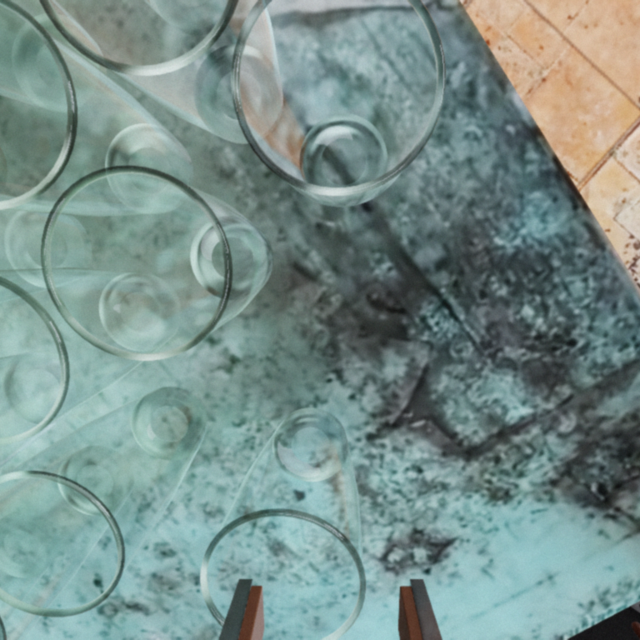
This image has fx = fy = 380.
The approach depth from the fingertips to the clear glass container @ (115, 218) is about 6.4 cm.
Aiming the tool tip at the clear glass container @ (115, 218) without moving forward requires 8.4 cm to the left and 10.9 cm up.
